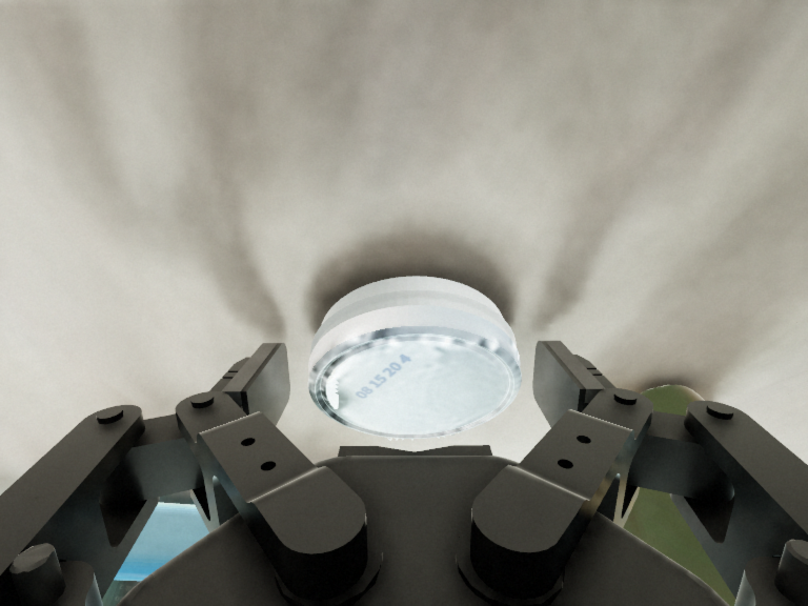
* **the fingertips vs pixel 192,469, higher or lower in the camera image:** Higher.
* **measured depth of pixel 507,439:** 21.3 centimeters.
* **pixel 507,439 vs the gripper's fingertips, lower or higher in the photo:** Lower.
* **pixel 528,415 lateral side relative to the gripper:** Right.
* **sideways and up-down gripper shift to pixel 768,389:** 15.2 centimeters to the right and 2.4 centimeters down.
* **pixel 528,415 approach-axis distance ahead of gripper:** 3.2 centimeters.
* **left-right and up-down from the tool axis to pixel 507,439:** 4.9 centimeters to the right and 6.3 centimeters down.
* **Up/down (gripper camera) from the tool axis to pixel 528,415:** Down.
